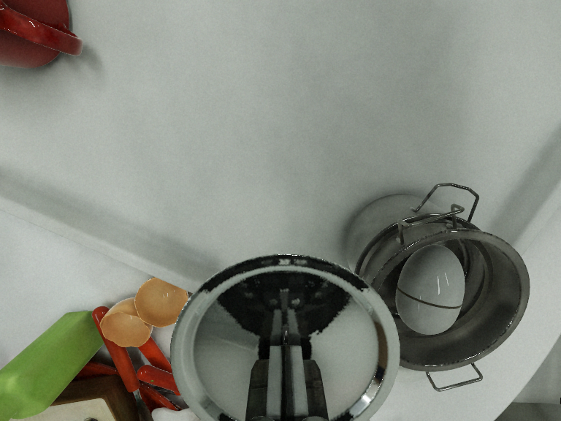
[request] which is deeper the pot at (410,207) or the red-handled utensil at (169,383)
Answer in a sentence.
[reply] From the camera's viewpoint, the farther of the pot at (410,207) and the red-handled utensil at (169,383) is the red-handled utensil.
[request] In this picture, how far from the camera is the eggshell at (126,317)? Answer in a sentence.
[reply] Along the camera's viewing axis, the eggshell at (126,317) is 12.4 inches out.
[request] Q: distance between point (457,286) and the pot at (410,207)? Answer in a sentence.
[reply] The real-world distance between point (457,286) and the pot at (410,207) is approximately 2.3 inches.
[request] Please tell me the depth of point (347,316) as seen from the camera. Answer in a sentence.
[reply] Point (347,316) sits 5.5 inches from the camera.
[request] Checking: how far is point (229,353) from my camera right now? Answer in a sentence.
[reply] The depth of point (229,353) is 5.6 inches.
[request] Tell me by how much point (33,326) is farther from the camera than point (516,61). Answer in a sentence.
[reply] The difference in camera distance, point (33,326) minus point (516,61), is 3.9 inches.
